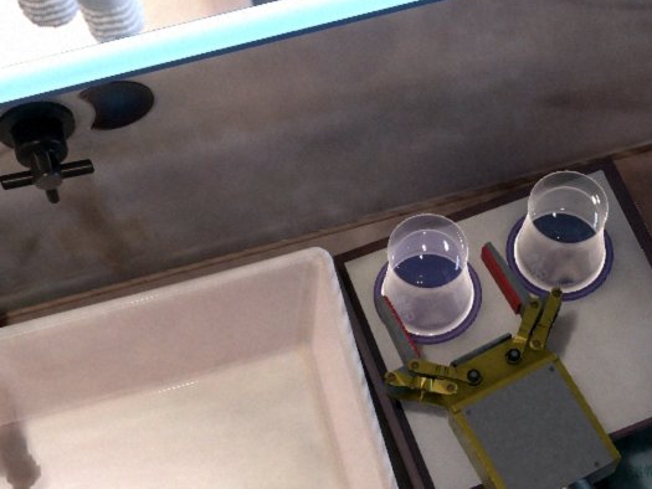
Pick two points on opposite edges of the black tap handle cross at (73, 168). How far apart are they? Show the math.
True span ≈ 2.3 cm
Opposite edges: (60, 171), (92, 165)
Apparent span = sqrt((92 - 60)^2 + (171 - 165)^2) = 33 px
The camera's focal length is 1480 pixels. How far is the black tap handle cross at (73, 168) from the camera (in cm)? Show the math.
Depth = focal length * true span / apparent span = 1480 * 2.3 / 33 = 103.2 cm
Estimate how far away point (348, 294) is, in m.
1.218
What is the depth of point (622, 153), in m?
1.378
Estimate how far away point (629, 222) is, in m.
1.243
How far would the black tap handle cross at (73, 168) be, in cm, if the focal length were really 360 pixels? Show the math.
Depth = focal length * true span / apparent span = 360 * 2.3 / 33 = 25.1 cm
